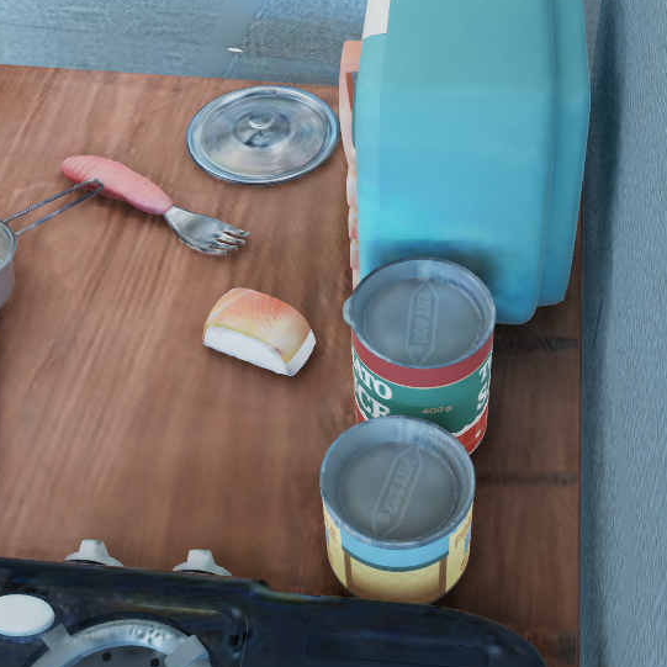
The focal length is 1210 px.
Operator: Say the depth of the teal toy microwave at (486, 157).
Robot: ~54.5 centimetres.
Operator: How much distance separates the camera from the white stove button at (8, 613)?
Robot: ~50.3 centimetres.
Operator: From this vantage point, how far off is the silver pot lid at (259, 148)?
Robot: ~74.4 centimetres.
Operator: What's the spatial distance between the silver pot lid at (259, 148) and the white stove button at (8, 613)?
Robot: ~34.3 centimetres.
Operator: For this image, is the camera closer to the surface at (154, 192) or not, when compared with the surface at (257, 634)?
Robot: Nope.
Operator: Estimate depth: the surface at (173, 481).
Robot: ~59.5 centimetres.
Operator: dist the surface at (32, 660) to the teal toy microwave at (486, 157)?
Robot: ~28.8 centimetres.
